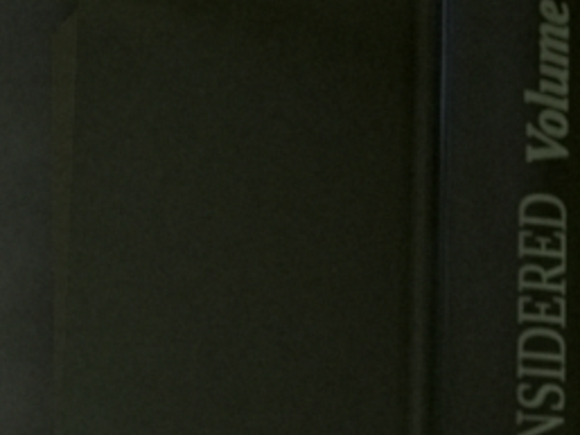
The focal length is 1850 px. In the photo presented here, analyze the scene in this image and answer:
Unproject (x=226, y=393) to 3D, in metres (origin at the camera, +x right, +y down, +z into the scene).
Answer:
(-0.009, 0.025, 0.259)

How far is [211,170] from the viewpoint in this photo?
0.274 metres

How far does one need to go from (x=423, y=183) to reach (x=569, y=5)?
0.026 meters

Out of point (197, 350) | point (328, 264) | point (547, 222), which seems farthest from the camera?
point (197, 350)

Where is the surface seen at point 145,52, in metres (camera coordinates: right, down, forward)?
(-0.024, -0.027, 0.309)

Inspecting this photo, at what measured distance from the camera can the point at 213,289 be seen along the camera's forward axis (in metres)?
0.268

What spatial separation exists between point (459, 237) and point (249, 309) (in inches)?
2.23

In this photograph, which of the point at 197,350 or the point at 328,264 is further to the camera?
the point at 197,350

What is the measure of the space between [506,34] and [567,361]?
0.120 feet

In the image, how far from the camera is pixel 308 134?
0.240 m

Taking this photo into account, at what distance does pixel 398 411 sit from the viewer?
0.209 m

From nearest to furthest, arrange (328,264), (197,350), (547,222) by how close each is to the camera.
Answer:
(547,222), (328,264), (197,350)

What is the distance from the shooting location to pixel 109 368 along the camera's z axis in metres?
0.312

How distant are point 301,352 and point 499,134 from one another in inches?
1.79

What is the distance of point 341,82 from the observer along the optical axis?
0.232m

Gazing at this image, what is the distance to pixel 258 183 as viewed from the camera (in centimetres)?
25.5

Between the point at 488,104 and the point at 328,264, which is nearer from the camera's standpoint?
the point at 488,104

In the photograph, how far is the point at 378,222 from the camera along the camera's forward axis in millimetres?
218

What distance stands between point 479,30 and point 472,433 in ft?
0.146

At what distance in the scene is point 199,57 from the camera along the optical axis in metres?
0.283

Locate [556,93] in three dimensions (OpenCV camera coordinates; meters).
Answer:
(0.029, -0.014, 0.208)

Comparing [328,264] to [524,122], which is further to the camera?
[328,264]
